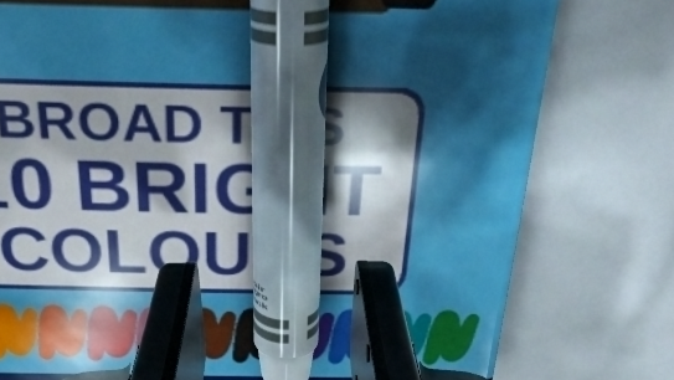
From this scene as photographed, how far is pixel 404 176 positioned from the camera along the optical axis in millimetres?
166

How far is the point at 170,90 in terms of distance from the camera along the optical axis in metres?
0.154

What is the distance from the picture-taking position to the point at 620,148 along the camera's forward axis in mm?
189

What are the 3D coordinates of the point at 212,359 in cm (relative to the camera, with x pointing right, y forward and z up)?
(-3.1, 18.1, -4.2)

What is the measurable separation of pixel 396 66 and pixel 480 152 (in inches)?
1.08

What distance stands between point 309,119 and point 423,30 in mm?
31

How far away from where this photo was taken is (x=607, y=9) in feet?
0.575

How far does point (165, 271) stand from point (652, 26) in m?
0.125

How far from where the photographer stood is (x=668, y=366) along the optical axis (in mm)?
216

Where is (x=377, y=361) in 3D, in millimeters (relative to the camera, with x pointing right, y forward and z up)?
(6, 103, -24)

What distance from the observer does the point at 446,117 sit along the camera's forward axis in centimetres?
16.2

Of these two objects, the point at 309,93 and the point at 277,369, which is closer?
the point at 309,93

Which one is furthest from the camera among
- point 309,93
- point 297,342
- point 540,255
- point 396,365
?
point 540,255

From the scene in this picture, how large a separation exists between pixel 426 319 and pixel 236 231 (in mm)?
52

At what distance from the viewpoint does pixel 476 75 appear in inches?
6.26

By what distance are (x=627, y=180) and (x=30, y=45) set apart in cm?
14.4

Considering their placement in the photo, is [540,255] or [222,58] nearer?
[222,58]

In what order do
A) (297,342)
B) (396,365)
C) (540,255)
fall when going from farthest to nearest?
(540,255) → (297,342) → (396,365)

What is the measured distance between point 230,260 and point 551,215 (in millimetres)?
83

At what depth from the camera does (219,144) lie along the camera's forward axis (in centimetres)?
15.9

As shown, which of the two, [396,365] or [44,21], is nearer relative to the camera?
[396,365]

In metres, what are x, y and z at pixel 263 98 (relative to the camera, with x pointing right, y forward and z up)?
(-0.014, 0.143, 0.017)

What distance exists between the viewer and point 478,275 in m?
0.178
